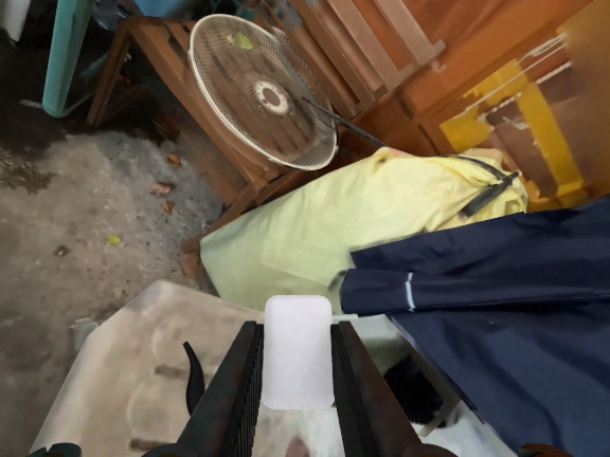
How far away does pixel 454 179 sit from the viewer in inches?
25.54

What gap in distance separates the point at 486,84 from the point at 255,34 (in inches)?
20.76

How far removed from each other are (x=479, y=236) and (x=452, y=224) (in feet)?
0.200

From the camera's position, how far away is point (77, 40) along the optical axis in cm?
63.4

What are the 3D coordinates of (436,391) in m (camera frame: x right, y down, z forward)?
(0.192, 0.239, 0.497)

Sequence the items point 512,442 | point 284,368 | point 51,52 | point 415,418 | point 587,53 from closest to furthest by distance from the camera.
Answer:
point 284,368 → point 512,442 → point 415,418 → point 587,53 → point 51,52

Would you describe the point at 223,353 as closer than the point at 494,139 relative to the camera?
Yes

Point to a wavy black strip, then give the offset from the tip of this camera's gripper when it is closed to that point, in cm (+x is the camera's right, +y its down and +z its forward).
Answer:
[195,373], offset (-11.1, 10.5, 22.0)

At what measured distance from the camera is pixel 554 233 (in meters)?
0.531

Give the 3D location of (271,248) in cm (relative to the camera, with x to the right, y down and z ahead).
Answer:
(-7.4, 4.3, 73.0)

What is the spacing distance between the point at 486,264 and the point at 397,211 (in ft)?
0.524

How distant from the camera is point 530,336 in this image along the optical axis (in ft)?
1.331

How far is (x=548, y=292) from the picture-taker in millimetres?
421

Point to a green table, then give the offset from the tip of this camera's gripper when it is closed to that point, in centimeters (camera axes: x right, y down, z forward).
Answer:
[64,62], offset (-48.8, -38.3, 54.4)

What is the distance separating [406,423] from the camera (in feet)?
0.234

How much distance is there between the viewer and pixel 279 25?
2.519 feet

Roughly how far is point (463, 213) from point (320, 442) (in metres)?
0.460

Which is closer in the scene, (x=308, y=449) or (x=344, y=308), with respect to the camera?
(x=308, y=449)

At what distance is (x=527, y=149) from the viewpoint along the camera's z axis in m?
0.712

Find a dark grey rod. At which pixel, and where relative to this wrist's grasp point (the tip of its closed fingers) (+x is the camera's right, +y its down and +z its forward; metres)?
(350, 127), offset (0.107, -0.283, 0.668)
